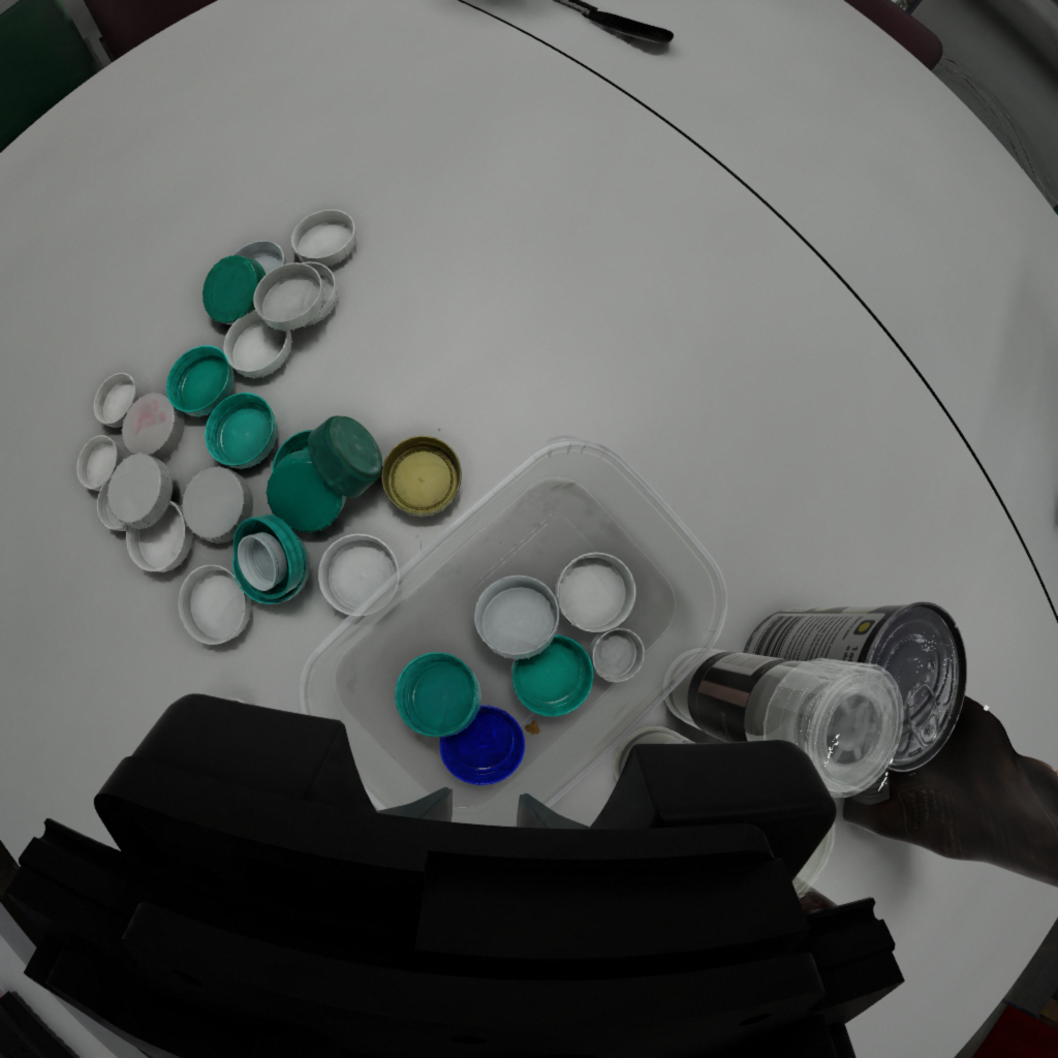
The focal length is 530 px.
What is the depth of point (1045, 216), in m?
0.460
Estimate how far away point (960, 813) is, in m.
0.192
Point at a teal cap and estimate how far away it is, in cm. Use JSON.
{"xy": [423, 701], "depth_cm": 24.8}
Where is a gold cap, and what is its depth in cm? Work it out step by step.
Pixel: (426, 464)
Edge pixels: (381, 476), (461, 476)
Apparent size = 461 - 381 = 80 px
Real size ≈ 4.0 cm
Distance = focal length · real size / apparent size = 530 · 4.0 / 80 = 26.5 cm
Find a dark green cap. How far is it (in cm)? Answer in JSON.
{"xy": [359, 455], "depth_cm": 24.2}
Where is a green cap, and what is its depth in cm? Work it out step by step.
Pixel: (567, 687)
Edge pixels: (519, 699), (589, 657)
Apparent size = √((589 - 519)² + (699 - 657)²) = 82 px
Real size ≈ 4.0 cm
Distance = focal length · real size / apparent size = 530 · 4.0 / 82 = 25.9 cm
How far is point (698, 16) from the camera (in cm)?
38.3
